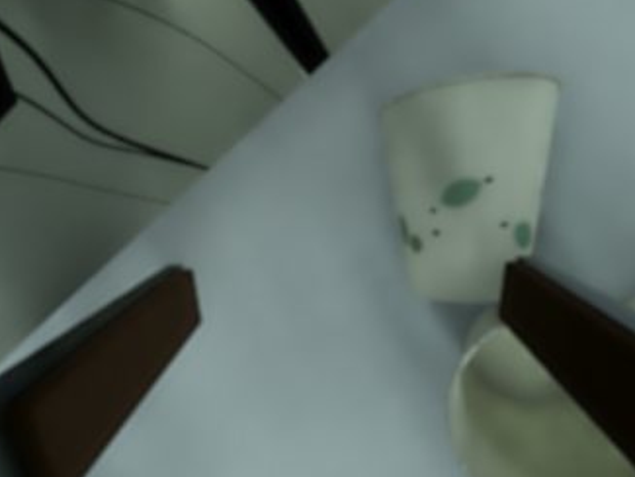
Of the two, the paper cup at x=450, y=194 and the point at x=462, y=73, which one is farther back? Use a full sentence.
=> Seen from the camera, of the paper cup at x=450, y=194 and the point at x=462, y=73 the further one is the point at x=462, y=73.
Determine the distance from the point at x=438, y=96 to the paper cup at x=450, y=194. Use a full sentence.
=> As the crow flies, the point at x=438, y=96 to the paper cup at x=450, y=194 is 3.5cm.
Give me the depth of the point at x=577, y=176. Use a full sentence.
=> The distance from the camera to the point at x=577, y=176 is 16.7cm.
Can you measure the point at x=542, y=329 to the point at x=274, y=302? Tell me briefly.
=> Straight-line distance, the point at x=542, y=329 to the point at x=274, y=302: 17.9cm.
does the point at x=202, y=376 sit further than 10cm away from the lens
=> yes
